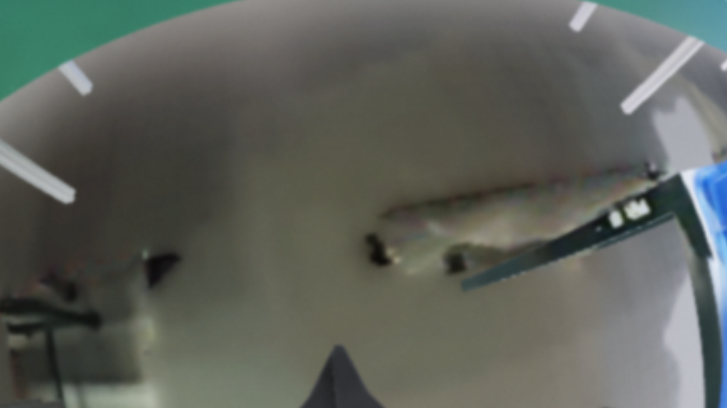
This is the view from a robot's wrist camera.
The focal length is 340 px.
**If you want to line up with point (652, 215), is it a left or a right move?**
right

**how far is the hand from point (536, 256) at the finger tips**
0.428 m

**Lateral offset direction of point (603, 227) relative to the TCP: left or right?**
right

**What is the depth gap between the gripper fingertips and point (603, 227), along the approach direction only?**
0.174 m

